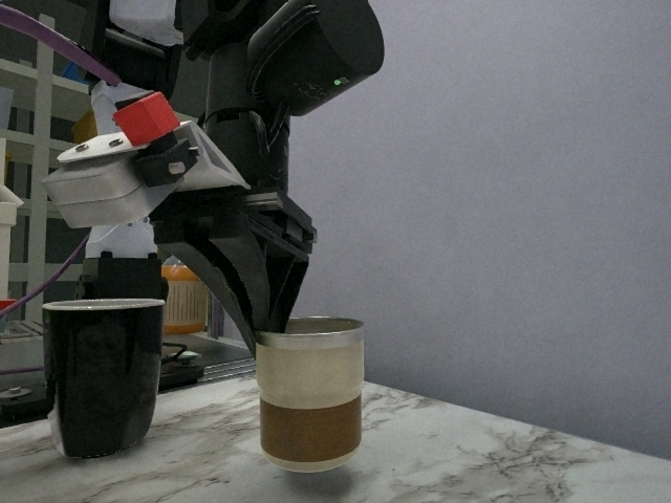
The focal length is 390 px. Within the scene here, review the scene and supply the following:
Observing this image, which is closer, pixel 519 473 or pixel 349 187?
pixel 519 473

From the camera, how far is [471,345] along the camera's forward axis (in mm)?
458

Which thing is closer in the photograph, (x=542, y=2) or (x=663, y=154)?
(x=663, y=154)

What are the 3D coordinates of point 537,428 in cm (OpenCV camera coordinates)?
(18.0, 15.8, 34.8)

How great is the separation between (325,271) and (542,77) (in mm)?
392

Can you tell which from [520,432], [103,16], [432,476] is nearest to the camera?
[432,476]

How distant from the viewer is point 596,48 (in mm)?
391

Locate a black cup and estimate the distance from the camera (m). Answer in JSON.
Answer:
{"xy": [90, 397], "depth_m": 0.278}

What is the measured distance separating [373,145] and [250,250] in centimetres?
42.2

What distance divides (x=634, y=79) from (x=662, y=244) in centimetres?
15.8

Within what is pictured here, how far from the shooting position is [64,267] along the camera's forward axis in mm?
432

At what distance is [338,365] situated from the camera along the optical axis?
234 mm

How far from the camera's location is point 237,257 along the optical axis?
0.22 meters

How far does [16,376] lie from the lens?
20.55 inches

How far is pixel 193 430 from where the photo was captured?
1.122 feet

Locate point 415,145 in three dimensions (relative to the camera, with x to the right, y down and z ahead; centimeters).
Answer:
(11.0, -14.6, 53.5)

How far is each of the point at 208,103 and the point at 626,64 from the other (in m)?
0.39

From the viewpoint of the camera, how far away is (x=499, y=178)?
450 mm
